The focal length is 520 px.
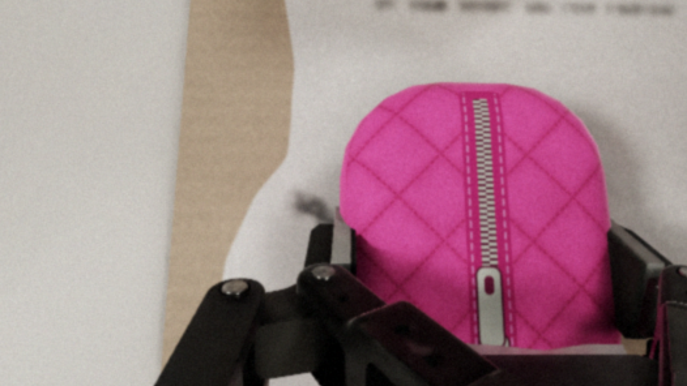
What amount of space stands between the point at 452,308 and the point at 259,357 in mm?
51

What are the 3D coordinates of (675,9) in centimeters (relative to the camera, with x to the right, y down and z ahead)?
(13.2, -7.3, 19.6)

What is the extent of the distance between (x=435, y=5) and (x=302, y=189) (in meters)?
0.088

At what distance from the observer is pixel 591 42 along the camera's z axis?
19.4 cm

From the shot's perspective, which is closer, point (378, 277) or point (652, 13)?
point (378, 277)

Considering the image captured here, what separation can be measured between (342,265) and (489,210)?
43 millimetres

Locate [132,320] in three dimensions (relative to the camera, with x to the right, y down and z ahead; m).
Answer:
(-0.070, 0.042, 0.180)

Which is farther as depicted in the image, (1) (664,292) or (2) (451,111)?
(2) (451,111)

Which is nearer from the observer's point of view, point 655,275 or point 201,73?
point 655,275

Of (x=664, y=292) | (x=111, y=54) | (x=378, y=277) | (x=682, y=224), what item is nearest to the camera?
(x=664, y=292)

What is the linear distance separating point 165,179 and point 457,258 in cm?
11.0

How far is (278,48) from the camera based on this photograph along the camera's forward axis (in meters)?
0.195

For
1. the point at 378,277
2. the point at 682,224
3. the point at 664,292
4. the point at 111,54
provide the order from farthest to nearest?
the point at 111,54, the point at 682,224, the point at 378,277, the point at 664,292

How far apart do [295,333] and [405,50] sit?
122 millimetres

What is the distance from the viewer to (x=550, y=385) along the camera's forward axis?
0.085 metres

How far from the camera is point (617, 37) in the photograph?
19.4cm

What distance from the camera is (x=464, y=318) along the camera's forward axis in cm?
13.3

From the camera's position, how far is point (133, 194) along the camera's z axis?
18.9 cm

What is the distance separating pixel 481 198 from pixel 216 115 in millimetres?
102

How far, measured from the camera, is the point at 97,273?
0.602ft

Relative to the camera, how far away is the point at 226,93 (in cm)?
19.2

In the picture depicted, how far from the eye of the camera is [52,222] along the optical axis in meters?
0.187

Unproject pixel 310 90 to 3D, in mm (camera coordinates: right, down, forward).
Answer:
(-12, -38, 192)
